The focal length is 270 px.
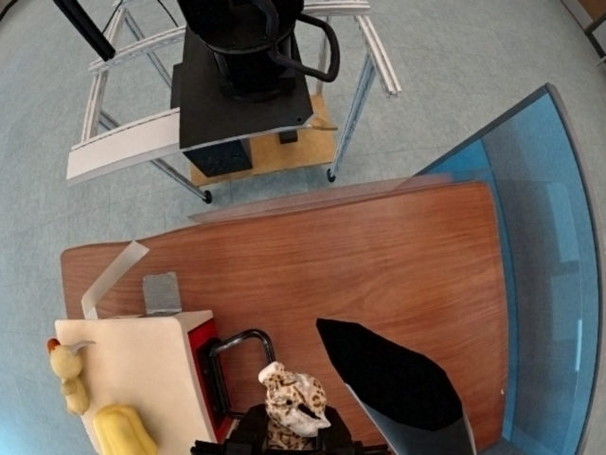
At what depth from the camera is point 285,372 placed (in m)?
0.132

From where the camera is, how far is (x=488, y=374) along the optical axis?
267 millimetres

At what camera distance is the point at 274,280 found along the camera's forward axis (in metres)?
0.283

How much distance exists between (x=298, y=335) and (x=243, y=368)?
0.241 feet

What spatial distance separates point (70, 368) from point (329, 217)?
0.964 feet

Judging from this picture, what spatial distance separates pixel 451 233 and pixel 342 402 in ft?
0.767

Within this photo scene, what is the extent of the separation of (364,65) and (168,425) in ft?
1.774

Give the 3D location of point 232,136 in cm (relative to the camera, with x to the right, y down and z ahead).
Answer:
(-8.1, -10.4, 29.5)

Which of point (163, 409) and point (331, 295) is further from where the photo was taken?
point (331, 295)

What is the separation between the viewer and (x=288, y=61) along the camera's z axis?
0.221m

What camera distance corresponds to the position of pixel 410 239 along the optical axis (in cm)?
29.1

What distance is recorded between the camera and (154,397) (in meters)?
0.168

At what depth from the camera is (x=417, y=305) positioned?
0.281 m

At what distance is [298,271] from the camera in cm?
28.5

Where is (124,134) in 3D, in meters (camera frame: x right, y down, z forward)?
(-0.239, -0.125, 0.297)

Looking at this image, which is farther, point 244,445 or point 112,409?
point 112,409
